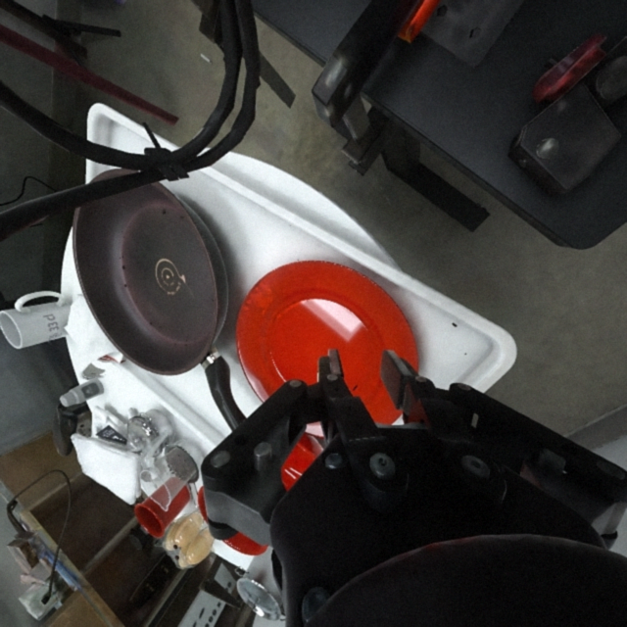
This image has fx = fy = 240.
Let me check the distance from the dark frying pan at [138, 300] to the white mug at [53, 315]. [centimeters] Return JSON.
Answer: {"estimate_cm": 25.1}
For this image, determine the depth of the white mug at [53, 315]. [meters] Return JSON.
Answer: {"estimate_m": 0.533}
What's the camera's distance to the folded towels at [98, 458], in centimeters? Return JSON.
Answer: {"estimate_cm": 56.9}
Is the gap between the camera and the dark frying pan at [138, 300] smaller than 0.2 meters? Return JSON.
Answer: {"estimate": false}
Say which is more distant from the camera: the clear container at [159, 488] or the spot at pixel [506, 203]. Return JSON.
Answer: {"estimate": "clear container at [159, 488]"}
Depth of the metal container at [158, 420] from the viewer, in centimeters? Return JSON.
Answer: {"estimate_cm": 52.1}
